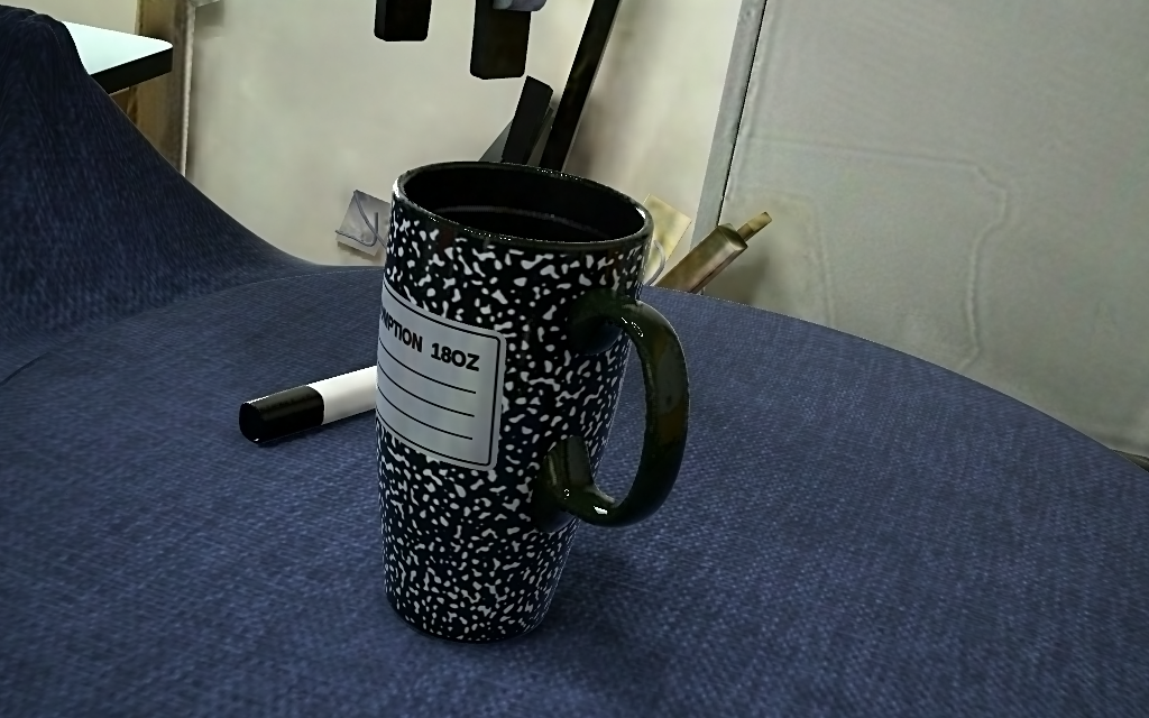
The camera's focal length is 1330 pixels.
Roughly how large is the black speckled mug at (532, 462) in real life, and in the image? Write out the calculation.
Actual size ~ 16.7 cm
Edges: (532, 166), (532, 629)
Size in pixels = 629 - 166 = 463 px
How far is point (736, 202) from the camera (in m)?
1.43
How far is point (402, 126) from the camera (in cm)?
178.4
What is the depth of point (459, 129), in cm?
177.0
